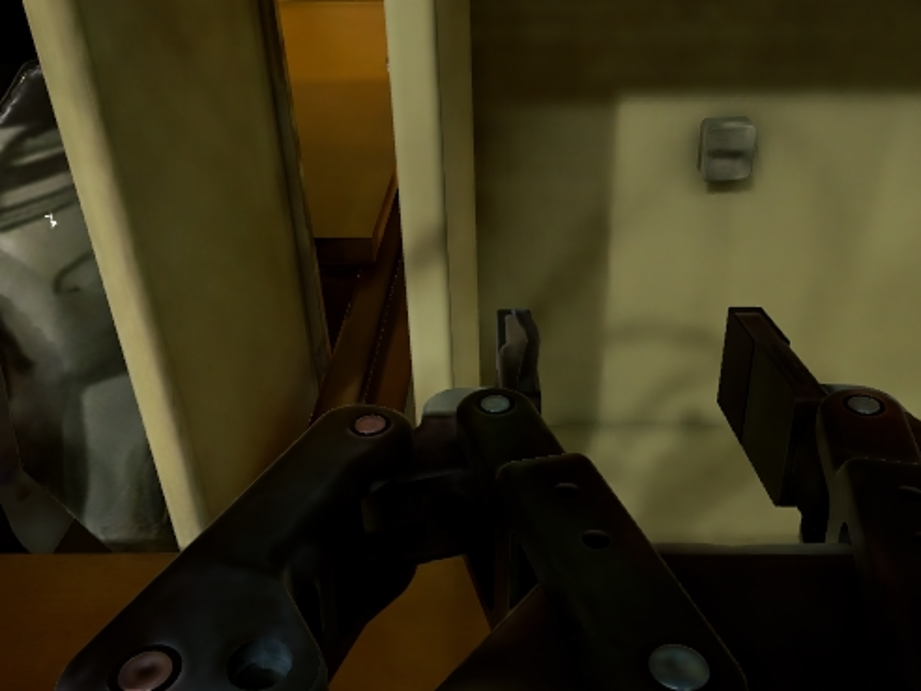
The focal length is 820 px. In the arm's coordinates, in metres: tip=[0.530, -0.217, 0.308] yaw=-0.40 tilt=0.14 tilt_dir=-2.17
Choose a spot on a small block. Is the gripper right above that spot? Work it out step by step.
Small block: at (730, 161)
Spot straight below the gripper: (562, 70)
Offset right in the image ≈ 0.076 m
Offset up in the image ≈ -0.036 m
Image right, in the arm's axes = (cos(yaw), sin(yaw)) = (cos(-0.40), sin(-0.40)) = (0.921, -0.389)
Image up, in the arm's axes = (-sin(yaw), cos(yaw)) = (0.389, 0.921)
Move = offset right × image right + offset up × image up = 0.076 × (0.921, -0.389) + (-0.036) × (0.389, 0.921) = (0.056, -0.063) m
Goal = tip + move = (0.530, -0.217) + (0.056, -0.063) = (0.586, -0.280) m
Distance to move = √(0.056² + (-0.063)²) = 0.084 m
Lined up (within 0.02 m)? 0.084 ≥ 0.02, so no
